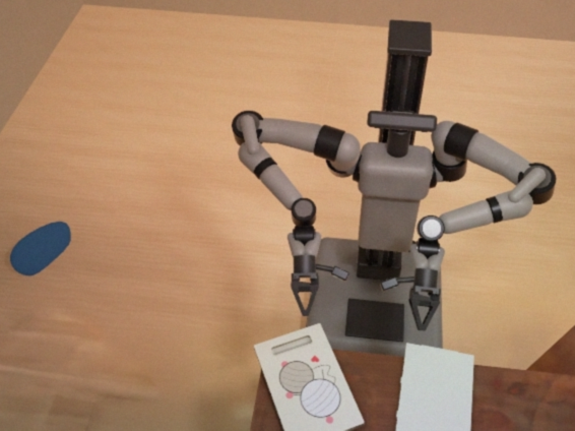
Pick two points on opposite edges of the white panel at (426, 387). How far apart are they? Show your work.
Actual size: about 16.5 cm
Opposite edges: (401, 386), (472, 390)
Size in pixels = sqrt((472 - 401)^2 + (390 - 386)^2) = 71 px
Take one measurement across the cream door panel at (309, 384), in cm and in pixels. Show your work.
Actual size: about 17.5 cm
Opposite edges: (272, 398), (342, 373)
Size in pixels = sqrt((342 - 272)^2 + (398 - 373)^2) = 74 px
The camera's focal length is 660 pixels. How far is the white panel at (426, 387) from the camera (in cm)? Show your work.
Depth = focal length * actual size / size in pixels = 660 * 16.5 / 71 = 153.4 cm
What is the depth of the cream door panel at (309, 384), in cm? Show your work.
Depth = focal length * actual size / size in pixels = 660 * 17.5 / 74 = 156.1 cm
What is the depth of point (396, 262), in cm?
236.2
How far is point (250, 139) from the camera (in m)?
1.716
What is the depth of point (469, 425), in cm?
149.2
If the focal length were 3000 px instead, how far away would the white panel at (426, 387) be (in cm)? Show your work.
Depth = focal length * actual size / size in pixels = 3000 * 16.5 / 71 = 697.2 cm
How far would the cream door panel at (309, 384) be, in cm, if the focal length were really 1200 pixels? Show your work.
Depth = focal length * actual size / size in pixels = 1200 * 17.5 / 74 = 283.8 cm
